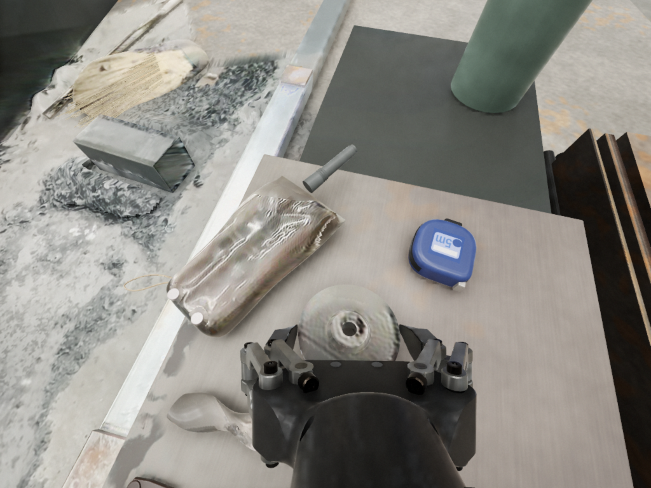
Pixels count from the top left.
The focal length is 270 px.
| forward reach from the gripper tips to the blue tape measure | 2.8 centimetres |
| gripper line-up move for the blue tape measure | right: 9.8 centimetres and up: 5.0 centimetres |
